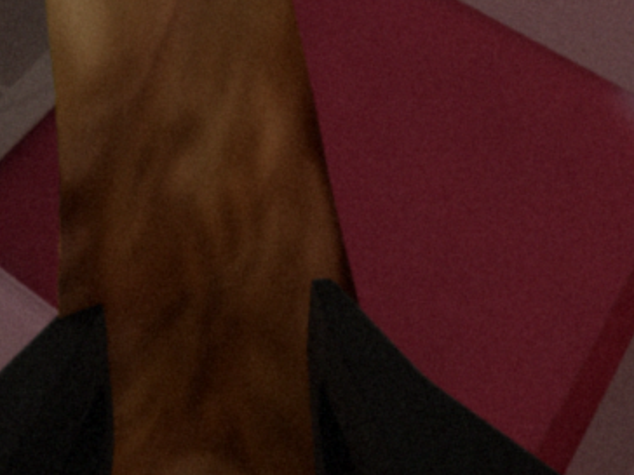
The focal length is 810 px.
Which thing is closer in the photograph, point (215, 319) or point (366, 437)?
point (366, 437)

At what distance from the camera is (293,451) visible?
0.134m

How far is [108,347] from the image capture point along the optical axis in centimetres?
10.6

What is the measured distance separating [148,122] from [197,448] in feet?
0.202

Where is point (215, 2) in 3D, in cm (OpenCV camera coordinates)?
(-1.4, -3.2, 10.8)

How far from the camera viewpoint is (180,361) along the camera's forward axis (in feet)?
0.398

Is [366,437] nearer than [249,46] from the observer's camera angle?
Yes

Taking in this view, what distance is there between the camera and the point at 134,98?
0.275 ft

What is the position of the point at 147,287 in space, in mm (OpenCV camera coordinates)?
(-23, 7, 108)

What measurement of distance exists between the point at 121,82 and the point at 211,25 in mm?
31

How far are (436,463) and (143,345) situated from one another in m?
0.057

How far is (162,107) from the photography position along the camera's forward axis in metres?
0.096

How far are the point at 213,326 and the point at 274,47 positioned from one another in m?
0.044

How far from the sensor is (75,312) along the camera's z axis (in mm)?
98

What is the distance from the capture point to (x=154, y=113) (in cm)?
9.3

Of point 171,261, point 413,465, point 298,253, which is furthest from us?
point 298,253

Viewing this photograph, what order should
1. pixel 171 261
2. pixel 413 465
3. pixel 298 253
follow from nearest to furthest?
1. pixel 413 465
2. pixel 171 261
3. pixel 298 253

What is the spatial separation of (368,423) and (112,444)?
1.87 inches

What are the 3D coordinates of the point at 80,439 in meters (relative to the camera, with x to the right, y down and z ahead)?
(-0.030, 0.026, 0.102)

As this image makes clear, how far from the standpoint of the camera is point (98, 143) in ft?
0.265

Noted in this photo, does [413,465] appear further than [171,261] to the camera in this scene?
No

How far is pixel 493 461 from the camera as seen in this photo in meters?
0.068

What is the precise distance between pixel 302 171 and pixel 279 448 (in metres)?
0.045
